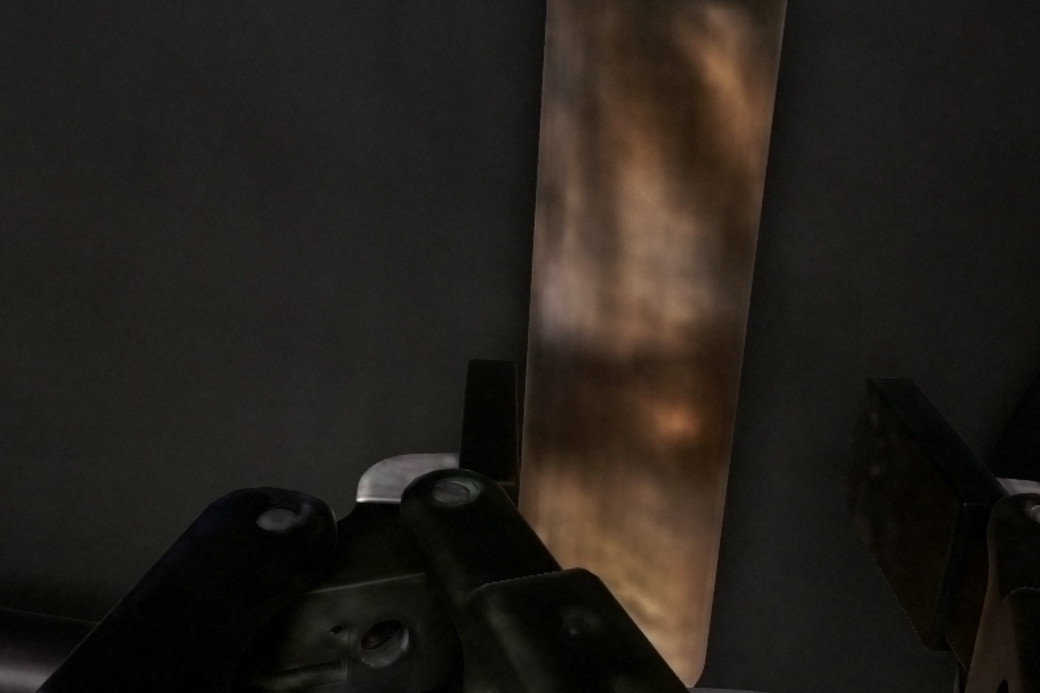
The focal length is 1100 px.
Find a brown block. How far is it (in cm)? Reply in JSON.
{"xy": [635, 91], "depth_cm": 14.6}
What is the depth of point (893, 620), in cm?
21.2
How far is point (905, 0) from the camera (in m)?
0.174
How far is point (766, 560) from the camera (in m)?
0.207
